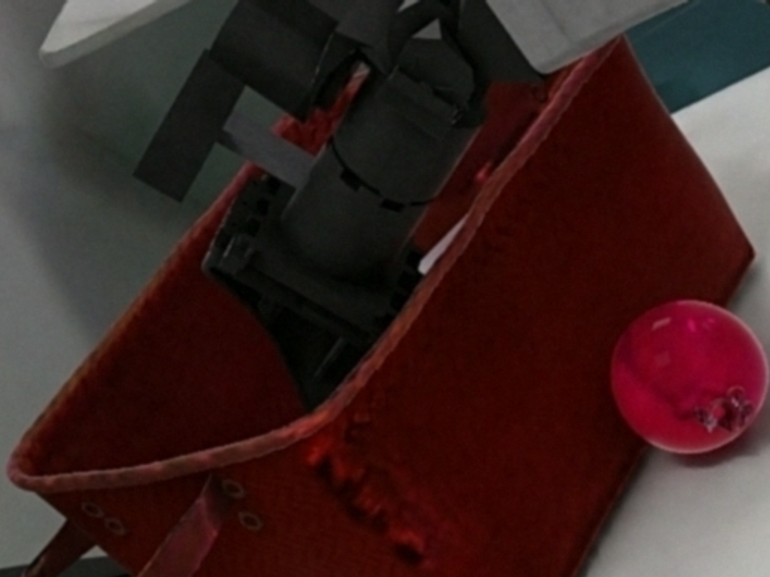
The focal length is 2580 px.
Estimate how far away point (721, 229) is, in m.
1.444
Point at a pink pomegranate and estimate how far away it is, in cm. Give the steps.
Pixel: (706, 350)
Opposite edges: (620, 410), (757, 342)
Size in the image = sqrt((757 - 620)**2 + (410 - 342)**2) = 153 px
Real size ~ 7.8 cm
Distance from the camera = focal length * real size / size in the image = 2580 * 7.8 / 153 = 131.5 cm
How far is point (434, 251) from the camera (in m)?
1.495
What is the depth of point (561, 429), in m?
1.310
